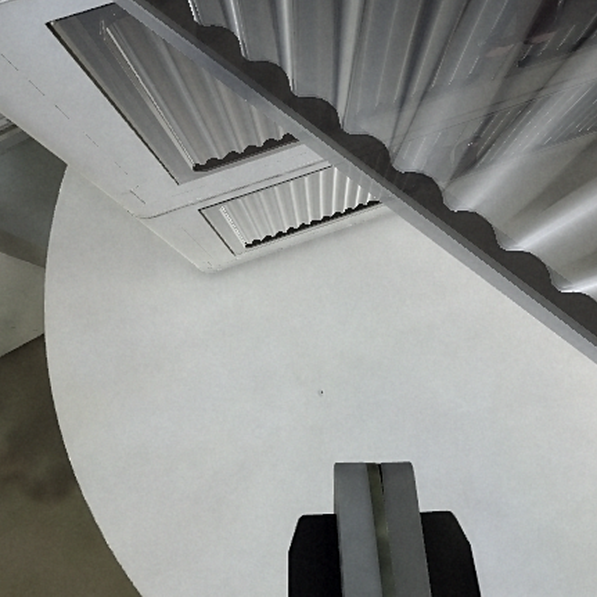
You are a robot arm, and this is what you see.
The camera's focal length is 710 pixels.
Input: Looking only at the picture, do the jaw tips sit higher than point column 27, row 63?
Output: No.
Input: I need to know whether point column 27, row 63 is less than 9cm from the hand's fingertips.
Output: No.
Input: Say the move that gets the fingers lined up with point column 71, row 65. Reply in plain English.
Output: Needs 9cm to the left and 1cm up to point at point column 71, row 65.
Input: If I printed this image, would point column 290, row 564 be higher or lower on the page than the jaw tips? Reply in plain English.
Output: In the image, point column 290, row 564 appears lower than the jaw tips.
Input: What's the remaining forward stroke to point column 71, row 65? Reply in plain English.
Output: 16cm.
